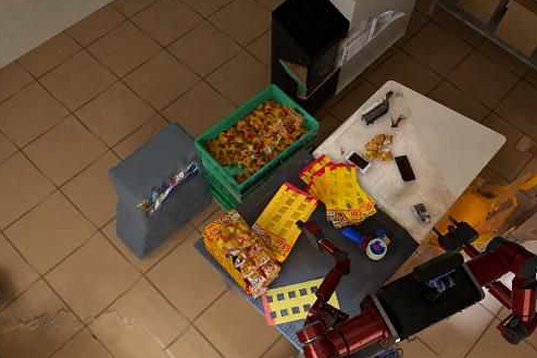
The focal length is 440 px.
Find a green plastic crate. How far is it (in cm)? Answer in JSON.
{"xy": [211, 164], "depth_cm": 247.4}
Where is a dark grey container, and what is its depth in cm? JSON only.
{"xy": [147, 196], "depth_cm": 252.6}
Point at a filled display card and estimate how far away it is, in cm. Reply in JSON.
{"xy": [239, 251], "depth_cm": 190.8}
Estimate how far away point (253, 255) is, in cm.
192.1
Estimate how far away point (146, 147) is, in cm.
261.9
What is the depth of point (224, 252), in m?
1.940
